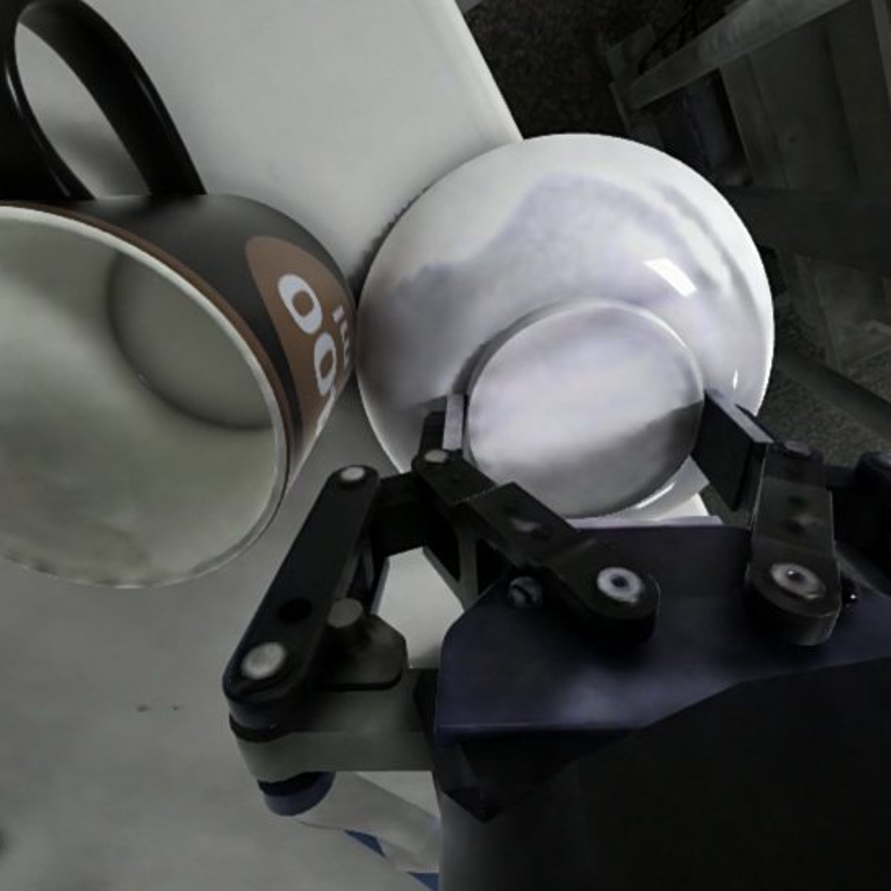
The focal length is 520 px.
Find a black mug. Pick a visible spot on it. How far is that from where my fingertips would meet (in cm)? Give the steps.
Where the fingertips would meet: pixel (576, 409), depth ≈ 17.3 cm
Black mug: pixel (225, 315), depth ≈ 10.2 cm
Ahead = object depth − fingertip depth = 10.2 − 17.3 = -7.1 cm
Right of the fingertips ≈ -8.1 cm
Down from the fingertips ≈ -1.7 cm
Straight-line distance = √(ahead² + right² + down²) = √((-7.1)² + (-8.1)² + (-1.7)²) = 10.9 cm
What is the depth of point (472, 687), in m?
0.07
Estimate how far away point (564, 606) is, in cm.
7.7
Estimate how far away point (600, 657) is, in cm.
7.2
